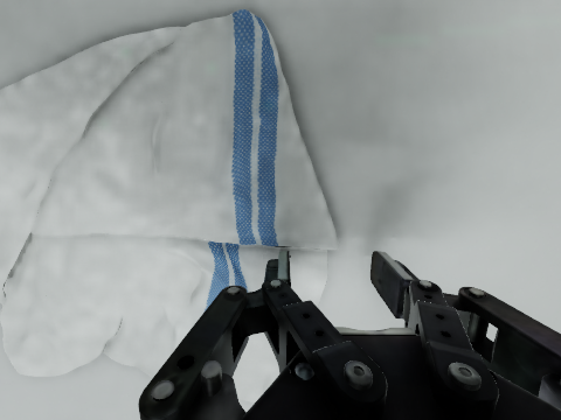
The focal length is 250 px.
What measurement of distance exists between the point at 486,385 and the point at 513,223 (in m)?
0.164

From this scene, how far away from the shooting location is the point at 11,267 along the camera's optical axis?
0.170 meters

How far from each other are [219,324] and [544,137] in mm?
219

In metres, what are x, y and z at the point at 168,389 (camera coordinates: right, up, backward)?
(-0.029, -0.046, -0.064)

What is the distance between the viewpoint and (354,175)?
0.170 meters

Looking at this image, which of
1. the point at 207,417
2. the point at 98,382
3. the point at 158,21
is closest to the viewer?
the point at 207,417

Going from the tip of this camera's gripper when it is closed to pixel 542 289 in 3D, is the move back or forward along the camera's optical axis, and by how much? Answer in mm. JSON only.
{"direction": "forward", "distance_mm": 25}

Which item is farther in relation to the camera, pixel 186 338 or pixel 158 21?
pixel 158 21

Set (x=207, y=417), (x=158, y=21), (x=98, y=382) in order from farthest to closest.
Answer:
(x=98, y=382), (x=158, y=21), (x=207, y=417)

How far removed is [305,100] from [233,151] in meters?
0.055

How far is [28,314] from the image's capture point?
0.599 ft

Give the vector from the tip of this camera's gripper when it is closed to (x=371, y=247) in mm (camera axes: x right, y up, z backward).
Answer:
(33, 7, -17)

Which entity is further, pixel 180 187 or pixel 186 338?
pixel 180 187

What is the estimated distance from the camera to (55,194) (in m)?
0.158

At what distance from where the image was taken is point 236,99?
148mm

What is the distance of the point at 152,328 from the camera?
191 millimetres

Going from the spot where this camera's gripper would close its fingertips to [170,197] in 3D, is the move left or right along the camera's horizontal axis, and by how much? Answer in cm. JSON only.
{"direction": "left", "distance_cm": 10.0}

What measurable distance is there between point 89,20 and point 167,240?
139 mm

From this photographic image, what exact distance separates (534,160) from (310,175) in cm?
14.4

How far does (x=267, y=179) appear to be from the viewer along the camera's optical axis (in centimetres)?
15.8

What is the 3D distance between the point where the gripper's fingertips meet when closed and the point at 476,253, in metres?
0.109

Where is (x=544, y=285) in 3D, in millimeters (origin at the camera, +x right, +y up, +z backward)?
(190, -54, -189)

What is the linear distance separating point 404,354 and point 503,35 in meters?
0.184

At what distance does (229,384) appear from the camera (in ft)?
0.243

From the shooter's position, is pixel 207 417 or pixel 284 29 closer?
pixel 207 417

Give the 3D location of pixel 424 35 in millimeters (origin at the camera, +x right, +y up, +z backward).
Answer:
(83, 101, -150)

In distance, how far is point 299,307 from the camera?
0.299 feet
